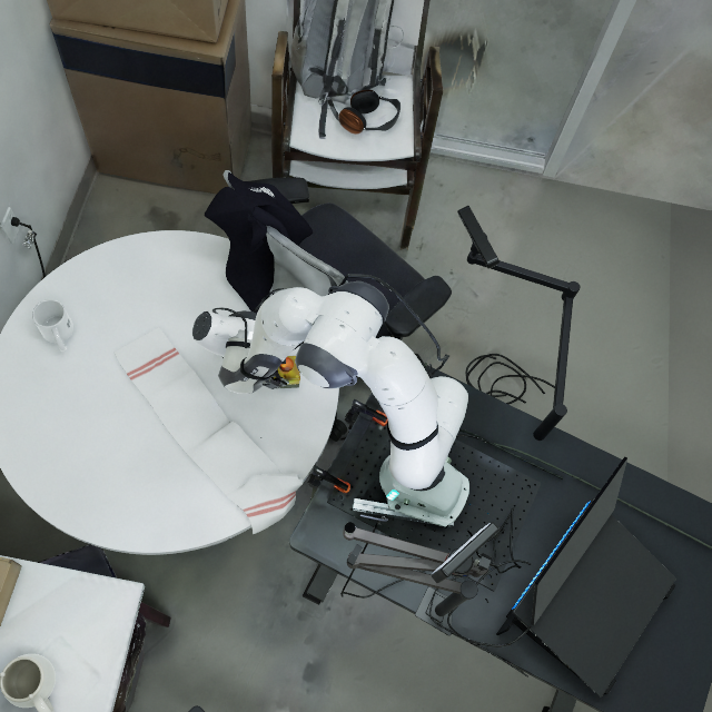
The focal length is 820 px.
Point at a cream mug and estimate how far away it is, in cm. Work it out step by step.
Pixel: (32, 682)
Edges: (27, 654), (27, 707)
Size in the image = 707 - 654 = 53 px
Actual size ≈ 11.0 cm
Distance = focal length × actual size / size in the image = 820 × 11.0 / 53 = 170.2 cm
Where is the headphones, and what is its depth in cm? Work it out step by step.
Pixel: (353, 119)
Edges: (340, 112), (400, 112)
Size in the image = 400 - 340 = 60 px
Actual size ≈ 20.4 cm
Distance = focal length × actual size / size in the image = 820 × 20.4 / 60 = 278.8 cm
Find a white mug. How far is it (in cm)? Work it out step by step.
Pixel: (45, 319)
Edges: (41, 301), (64, 340)
Size in the image = √((64 - 41)² + (340 - 301)²) = 45 px
Actual size ≈ 11.7 cm
Distance = focal length × actual size / size in the image = 820 × 11.7 / 45 = 213.2 cm
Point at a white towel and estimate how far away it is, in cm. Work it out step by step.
Pixel: (220, 443)
Edges: (137, 339), (284, 515)
Size in the image = √((284 - 137)² + (515 - 339)²) = 229 px
Actual size ≈ 61.7 cm
Distance = focal length × actual size / size in the image = 820 × 61.7 / 229 = 220.9 cm
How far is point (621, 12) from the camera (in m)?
2.67
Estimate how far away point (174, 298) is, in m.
2.25
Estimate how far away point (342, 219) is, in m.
2.73
